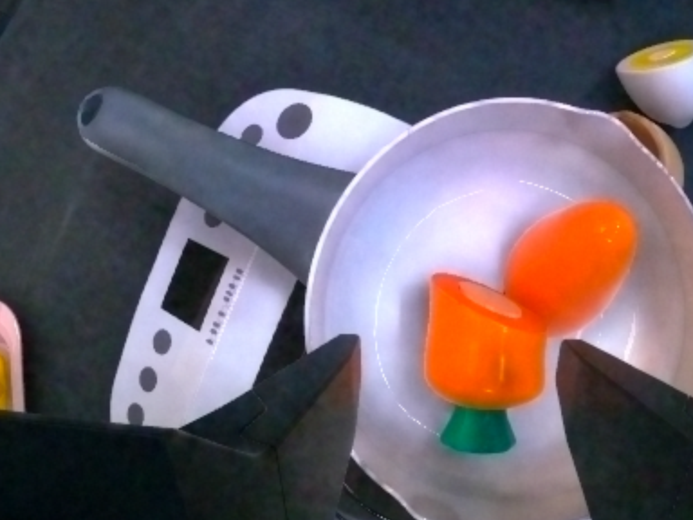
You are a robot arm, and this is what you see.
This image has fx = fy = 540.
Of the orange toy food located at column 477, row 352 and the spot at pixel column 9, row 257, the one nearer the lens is the orange toy food located at column 477, row 352.
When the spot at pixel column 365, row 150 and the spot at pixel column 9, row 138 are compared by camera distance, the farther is the spot at pixel column 9, row 138.
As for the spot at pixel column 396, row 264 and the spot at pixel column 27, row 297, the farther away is the spot at pixel column 27, row 297.
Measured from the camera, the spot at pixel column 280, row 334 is 17.1 centimetres away.
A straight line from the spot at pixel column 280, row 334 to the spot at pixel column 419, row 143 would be 7.3 centimetres long.
